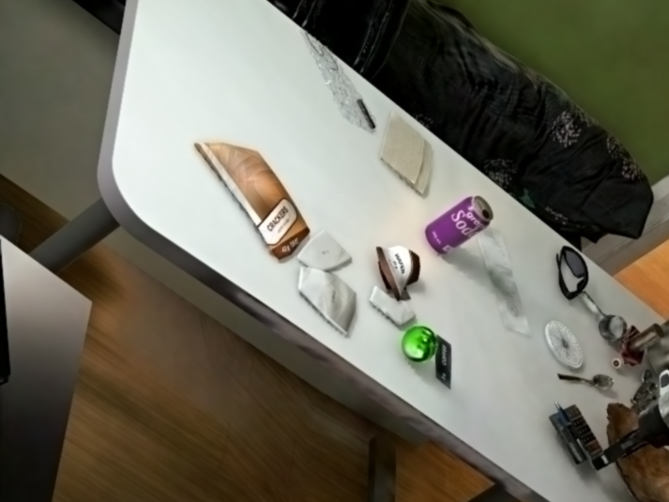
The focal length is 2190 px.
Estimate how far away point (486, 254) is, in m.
4.190
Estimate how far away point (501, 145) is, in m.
4.812
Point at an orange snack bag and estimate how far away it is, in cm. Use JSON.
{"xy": [236, 169], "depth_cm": 365.1}
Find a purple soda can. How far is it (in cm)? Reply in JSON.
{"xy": [441, 241], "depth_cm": 402.6}
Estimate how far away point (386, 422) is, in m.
4.946
